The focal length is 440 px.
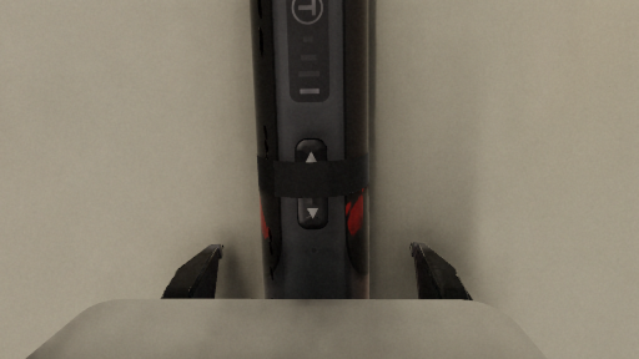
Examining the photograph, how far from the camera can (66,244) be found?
15.6cm

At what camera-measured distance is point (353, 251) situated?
0.12 meters

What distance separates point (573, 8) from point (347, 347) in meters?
0.15

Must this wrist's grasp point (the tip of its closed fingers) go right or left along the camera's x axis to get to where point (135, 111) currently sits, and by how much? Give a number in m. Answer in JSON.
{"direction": "left", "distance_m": 0.060}

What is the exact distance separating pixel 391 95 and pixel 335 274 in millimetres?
61

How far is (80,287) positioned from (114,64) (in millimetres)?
82

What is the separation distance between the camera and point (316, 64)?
11.1cm

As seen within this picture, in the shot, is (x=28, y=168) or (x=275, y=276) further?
(x=28, y=168)

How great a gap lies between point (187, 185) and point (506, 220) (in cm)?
11.1

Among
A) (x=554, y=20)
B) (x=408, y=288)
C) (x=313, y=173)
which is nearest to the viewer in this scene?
(x=313, y=173)

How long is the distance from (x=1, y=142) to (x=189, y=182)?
65 millimetres

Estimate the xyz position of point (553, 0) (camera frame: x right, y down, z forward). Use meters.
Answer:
(0.073, -0.056, 0.136)

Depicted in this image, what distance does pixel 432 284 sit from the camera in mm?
118

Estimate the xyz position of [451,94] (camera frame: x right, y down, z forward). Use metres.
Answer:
(0.043, -0.028, 0.143)

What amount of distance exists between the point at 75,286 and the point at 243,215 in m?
0.07

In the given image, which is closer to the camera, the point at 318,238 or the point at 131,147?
the point at 318,238

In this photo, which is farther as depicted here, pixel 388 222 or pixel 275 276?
pixel 388 222

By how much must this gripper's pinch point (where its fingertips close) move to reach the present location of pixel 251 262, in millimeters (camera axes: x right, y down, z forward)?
(-23, 7, 13)

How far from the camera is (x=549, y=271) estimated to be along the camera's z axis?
156mm

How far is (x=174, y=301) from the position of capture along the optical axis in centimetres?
3.6

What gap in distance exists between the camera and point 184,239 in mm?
155

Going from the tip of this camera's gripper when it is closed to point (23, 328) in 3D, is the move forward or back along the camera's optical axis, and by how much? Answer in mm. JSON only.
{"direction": "forward", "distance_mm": 20}

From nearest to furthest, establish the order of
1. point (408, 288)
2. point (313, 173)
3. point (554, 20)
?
point (313, 173) → point (554, 20) → point (408, 288)

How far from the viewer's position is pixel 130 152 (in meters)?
0.15

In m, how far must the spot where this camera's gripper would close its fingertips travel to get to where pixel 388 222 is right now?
0.03

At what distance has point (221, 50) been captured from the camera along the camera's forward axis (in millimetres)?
141

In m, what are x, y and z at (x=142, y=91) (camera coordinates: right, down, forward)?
(-0.058, -0.029, 0.144)
